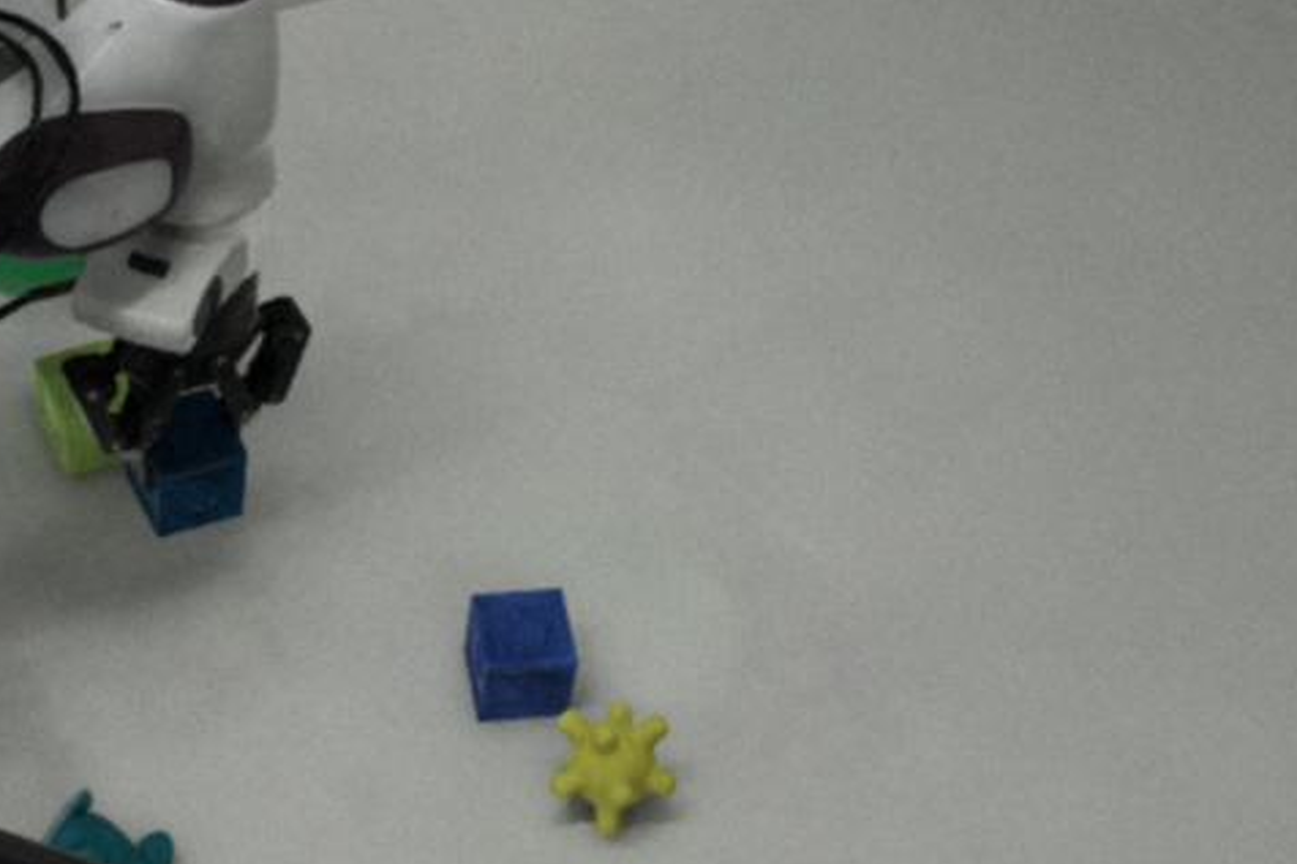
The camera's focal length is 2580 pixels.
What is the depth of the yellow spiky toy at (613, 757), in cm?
146.0
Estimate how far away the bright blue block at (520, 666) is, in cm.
152.4
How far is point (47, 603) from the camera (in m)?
1.529
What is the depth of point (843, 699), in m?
1.541
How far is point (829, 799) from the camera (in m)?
1.499
